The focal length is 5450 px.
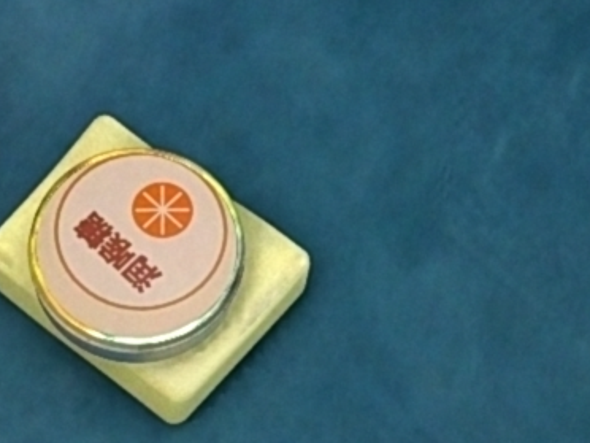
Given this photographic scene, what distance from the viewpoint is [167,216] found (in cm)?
195.0

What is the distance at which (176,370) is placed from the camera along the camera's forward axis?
6.394 feet

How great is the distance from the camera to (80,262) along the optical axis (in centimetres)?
194.2

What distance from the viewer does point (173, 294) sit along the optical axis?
1.938 m

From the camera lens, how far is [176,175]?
1.957m

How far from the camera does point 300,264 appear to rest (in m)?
1.967

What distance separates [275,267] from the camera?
6.449 feet

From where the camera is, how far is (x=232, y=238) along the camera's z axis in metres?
1.947

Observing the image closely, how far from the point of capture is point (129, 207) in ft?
6.400
